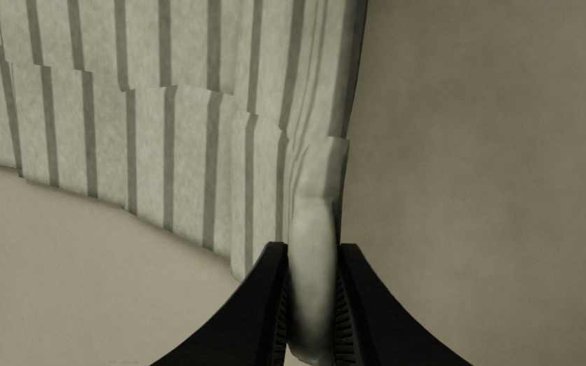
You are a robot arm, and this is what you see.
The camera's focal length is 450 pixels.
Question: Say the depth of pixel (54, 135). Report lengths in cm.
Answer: 24.0 cm

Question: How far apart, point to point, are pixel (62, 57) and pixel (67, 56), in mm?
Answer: 3 mm

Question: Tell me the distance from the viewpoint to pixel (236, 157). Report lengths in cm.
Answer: 18.0 cm

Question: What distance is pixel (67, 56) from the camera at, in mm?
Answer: 221 mm

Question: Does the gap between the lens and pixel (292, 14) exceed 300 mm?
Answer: No

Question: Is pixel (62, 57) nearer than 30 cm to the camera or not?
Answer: Yes

